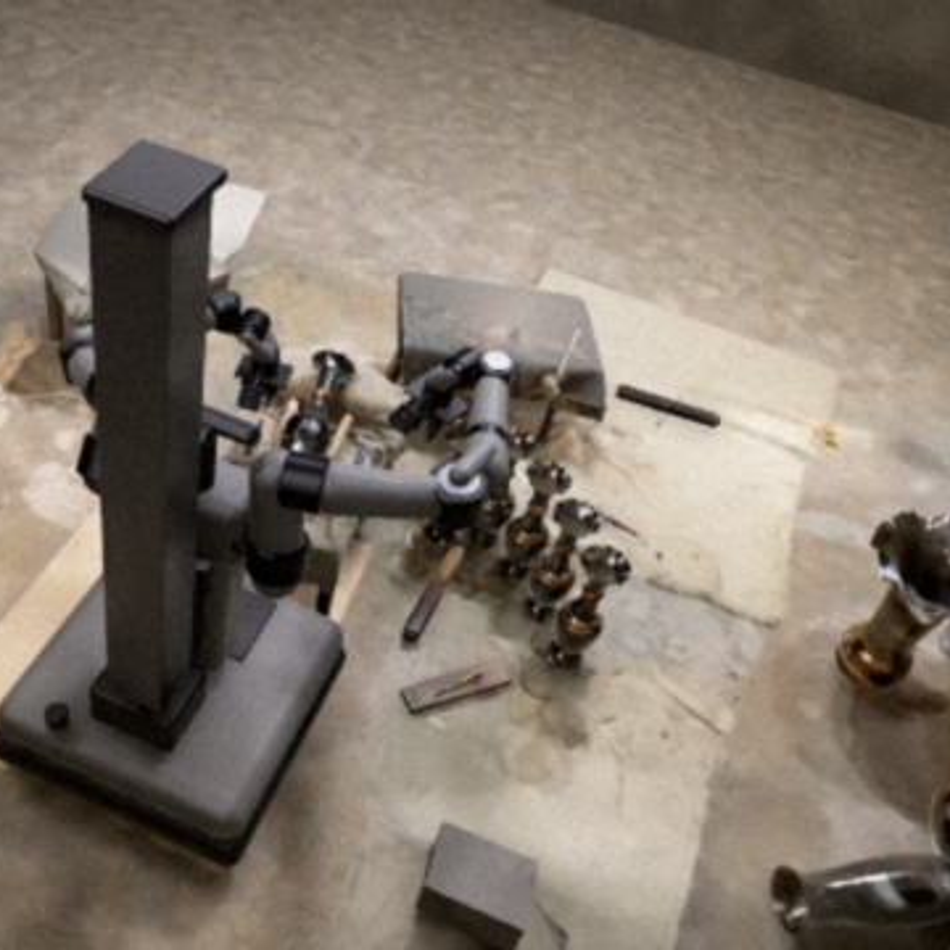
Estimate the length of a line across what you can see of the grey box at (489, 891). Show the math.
True span ≈ 18.3 cm
Opposite edges: (427, 864), (530, 909)
Span in pixels = sqrt((530 - 427)^2 + (909 - 864)^2) = 112 px
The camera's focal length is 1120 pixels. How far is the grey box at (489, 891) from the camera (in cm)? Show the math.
Depth = focal length * true span / span in pixels = 1120 * 18.3 / 112 = 183.0 cm
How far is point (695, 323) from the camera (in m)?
3.254
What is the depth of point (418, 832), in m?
2.028
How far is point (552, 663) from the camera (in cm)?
232.5
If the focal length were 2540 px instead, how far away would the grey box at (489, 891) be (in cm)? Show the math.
Depth = focal length * true span / span in pixels = 2540 * 18.3 / 112 = 415.0 cm
